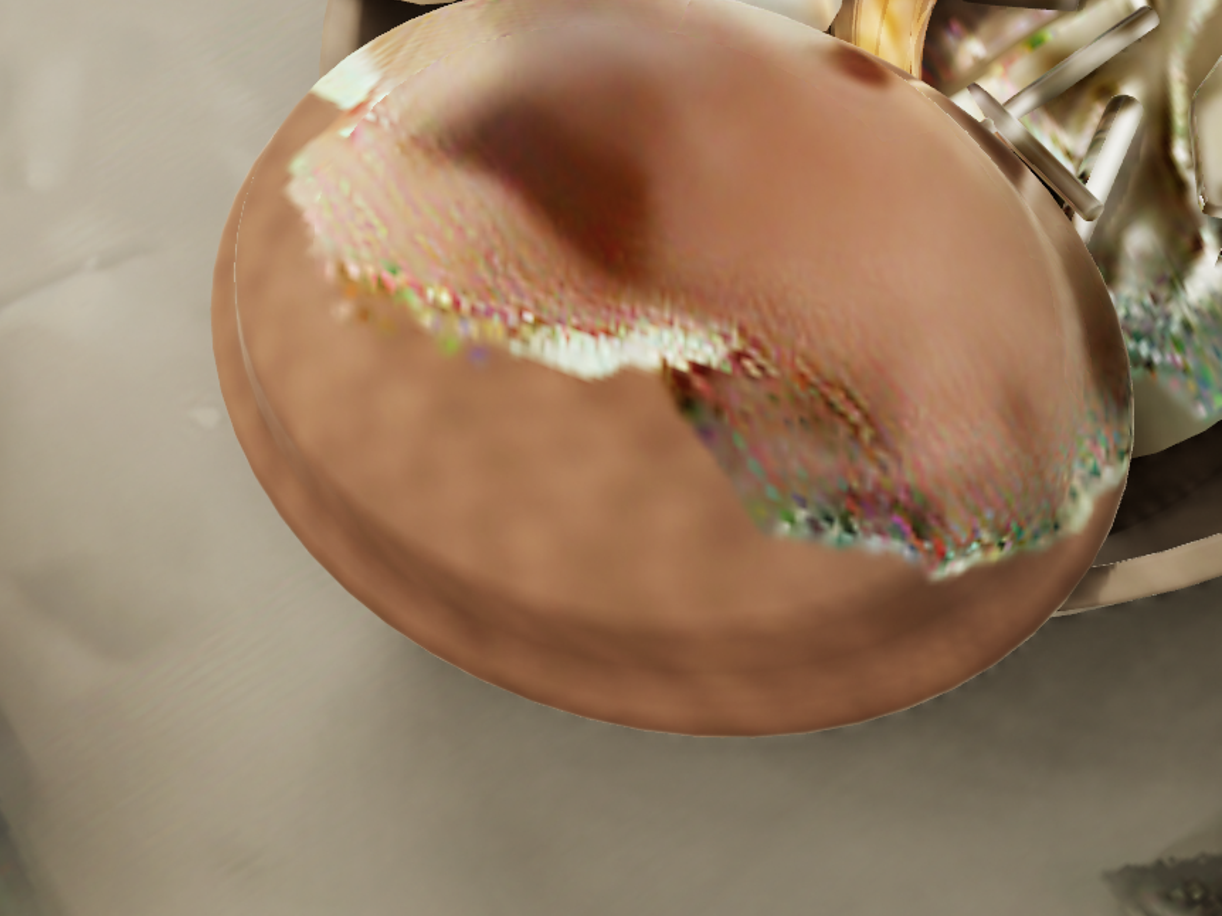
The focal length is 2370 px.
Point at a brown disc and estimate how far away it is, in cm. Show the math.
Pixel: (689, 352)
Opposite edges: (241, 186), (1103, 543)
Span in the image = √((1103 − 241)² + (543 − 186)²) = 933 px
Actual span ≈ 12.5 cm
Depth = focal length × actual span / span in the image = 2370 × 12.5 / 933 = 31.8 cm
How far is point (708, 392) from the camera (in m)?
0.301
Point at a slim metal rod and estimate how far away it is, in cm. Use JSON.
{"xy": [1093, 166], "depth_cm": 35.2}
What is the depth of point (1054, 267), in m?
0.315
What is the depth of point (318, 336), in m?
0.312
